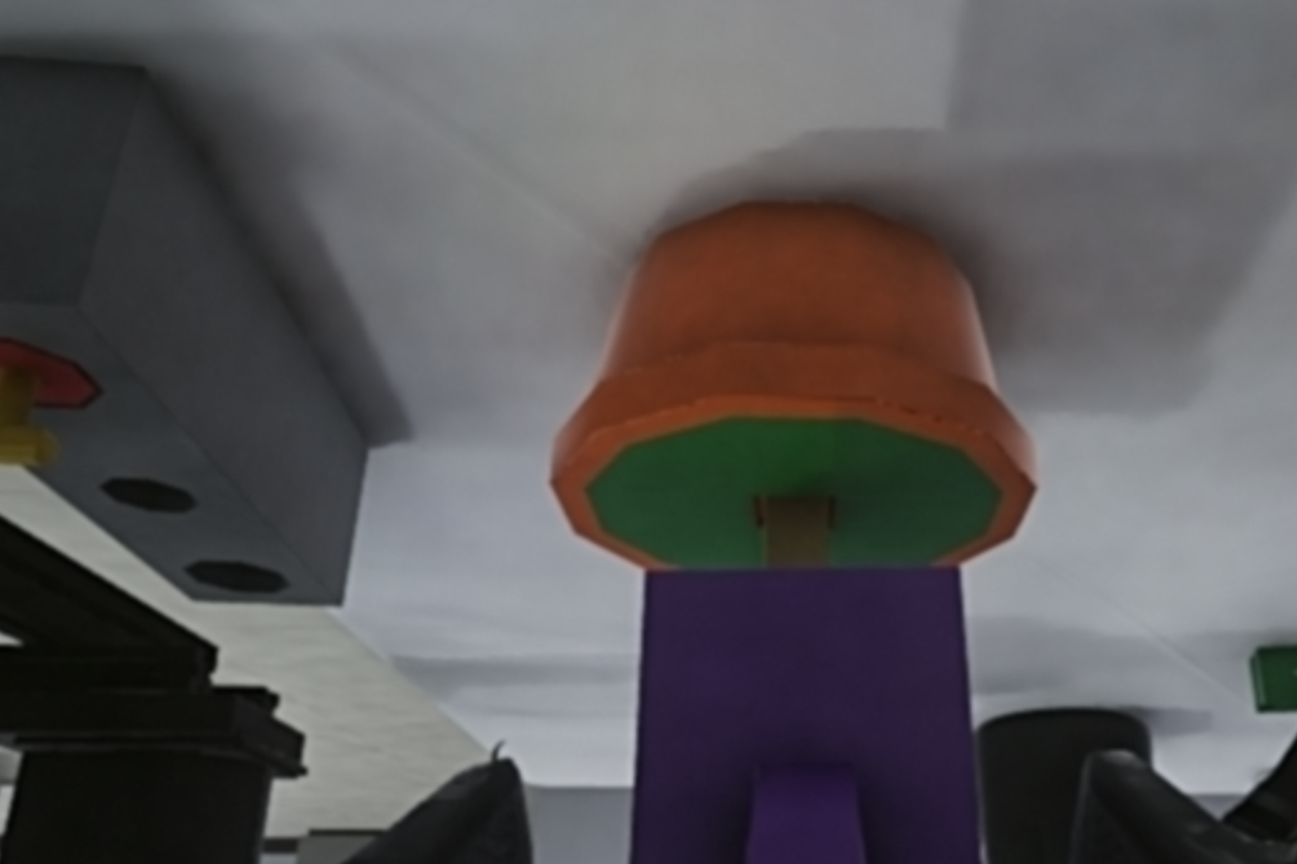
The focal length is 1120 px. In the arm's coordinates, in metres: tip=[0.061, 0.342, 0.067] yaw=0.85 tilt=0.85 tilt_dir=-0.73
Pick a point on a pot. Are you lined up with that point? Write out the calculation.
Pot: pixel (739, 391)
Spot straight below the gripper: (802, 752)
Offset right in the picture ≈ -0.010 m
Offset up in the picture ≈ -0.029 m (measured parallel to the ground, though from here the point appears above the landing spot)
Picture right, in the arm's axes = (cos(yaw), sin(yaw)) = (cos(0.85), sin(0.85)) = (0.660, 0.751)
Picture up, in the arm's axes = (-sin(yaw), cos(yaw)) = (-0.751, 0.660)
Move = offset right × picture right + offset up × picture up = -0.010 × (0.660, 0.751) + (-0.029) × (-0.751, 0.660) = (0.015, -0.027) m
Target = tip + move = (0.061, 0.342) + (0.015, -0.027) = (0.076, 0.315) m
Distance to move = √(0.015² + (-0.027)²) = 0.031 m
Lined up (within 0.02 m)? 0.031 ≥ 0.02, so no
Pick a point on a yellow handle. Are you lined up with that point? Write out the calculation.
Yellow handle: pixel (11, 439)
Spot straight below the gripper: (802, 752)
Offset right in the picture ≈ -0.118 m
Offset up in the picture ≈ -0.024 m (measured parallel to the ground, though from here the point appears above the landing spot)
Picture right, in the arm's axes = (cos(yaw), sin(yaw)) = (cos(0.85), sin(0.85)) = (0.660, 0.751)
Picture up, in the arm's axes = (-sin(yaw), cos(yaw)) = (-0.751, 0.660)
Move = offset right × picture right + offset up × picture up = -0.118 × (0.660, 0.751) + (-0.024) × (-0.751, 0.660) = (-0.060, -0.104) m
Target = tip + move = (0.061, 0.342) + (-0.060, -0.104) = (0.001, 0.238) m
Distance to move = √((-0.060)² + (-0.104)²) = 0.120 m
Lined up (within 0.02 m)? 0.120 ≥ 0.02, so no
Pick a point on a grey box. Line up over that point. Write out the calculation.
Grey box: pixel (181, 369)
Spot straight below the gripper: (802, 752)
Offset right in the picture ≈ -0.105 m
Offset up in the picture ≈ -0.039 m (measured parallel to the ground, though from here the point appears above the landing spot)
Picture right, in the arm's axes = (cos(yaw), sin(yaw)) = (cos(0.85), sin(0.85)) = (0.660, 0.751)
Picture up, in the arm's axes = (-sin(yaw), cos(yaw)) = (-0.751, 0.660)
Move = offset right × picture right + offset up × picture up = -0.105 × (0.660, 0.751) + (-0.039) × (-0.751, 0.660) = (-0.040, -0.105) m
Target = tip + move = (0.061, 0.342) + (-0.040, -0.105) = (0.021, 0.237) m
Distance to move = √((-0.040)² + (-0.105)²) = 0.112 m
Lined up already (within 0.02 m)? 0.112 ≥ 0.02, so no
